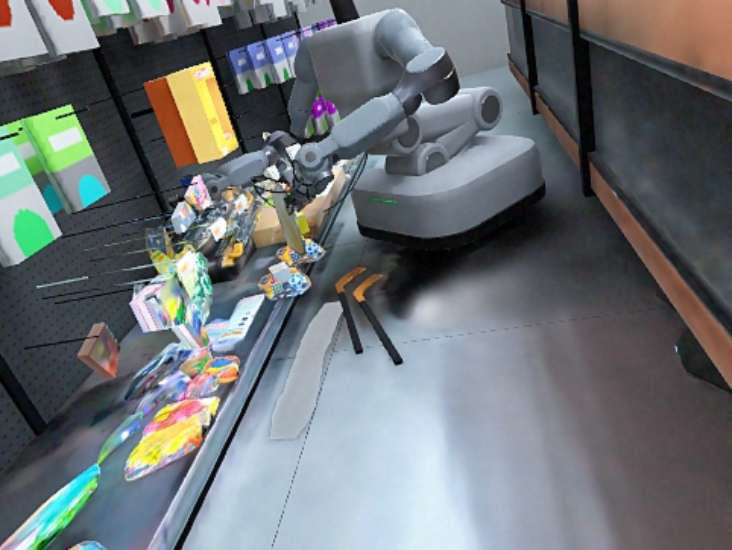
In this image, the depth of point (347, 61) is roughly 1.73 m.
In the depth comparison of point (151, 0) and point (190, 58), the closer one is point (151, 0).
Looking at point (275, 175) and the flat grey sheet located at (302, 394), what sits nearer the lens is the flat grey sheet located at (302, 394).
The flat grey sheet located at (302, 394) and point (397, 143) are 0.90 m apart.
The range from the camera to point (111, 476) is 1.07 m.
Of point (397, 143) and point (213, 410), the camera is farther from point (397, 143).
The straight-line distance between point (213, 410) and point (190, 58) is 1.78 m.
